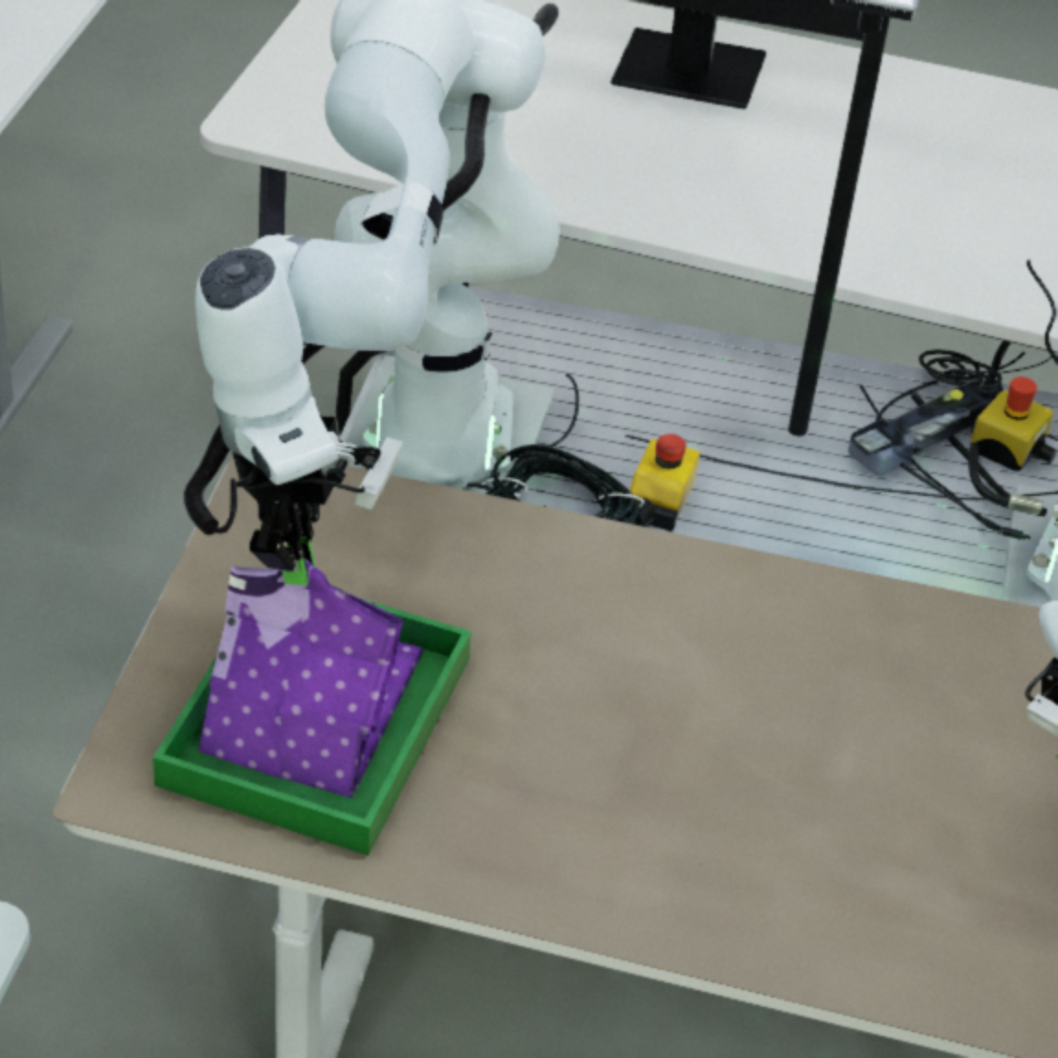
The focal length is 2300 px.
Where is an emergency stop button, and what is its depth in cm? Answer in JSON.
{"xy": [1014, 427], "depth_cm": 287.8}
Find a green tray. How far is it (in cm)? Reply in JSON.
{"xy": [193, 774], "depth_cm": 226.9}
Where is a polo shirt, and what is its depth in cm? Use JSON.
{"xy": [333, 647], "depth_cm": 227.6}
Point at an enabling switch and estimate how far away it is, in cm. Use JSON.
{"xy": [930, 417], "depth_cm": 292.1}
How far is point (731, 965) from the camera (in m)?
2.159
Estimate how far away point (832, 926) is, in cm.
219.4
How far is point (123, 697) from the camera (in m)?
2.397
